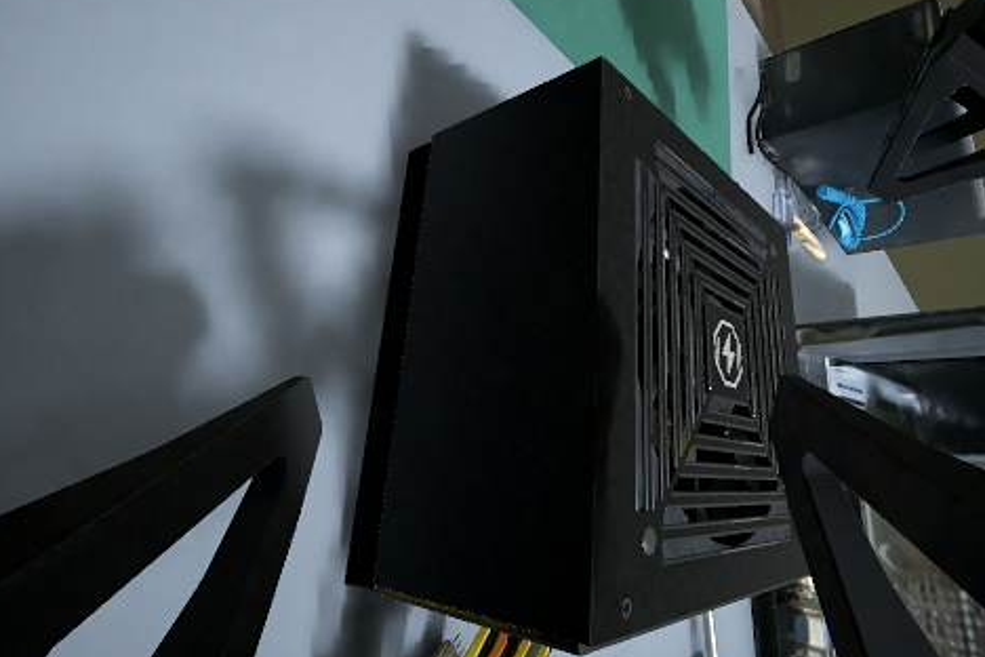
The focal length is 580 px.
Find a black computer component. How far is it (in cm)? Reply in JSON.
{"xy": [550, 512], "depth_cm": 12.8}
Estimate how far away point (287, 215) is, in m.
0.173
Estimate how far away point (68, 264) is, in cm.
13.1
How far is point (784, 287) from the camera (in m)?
0.250
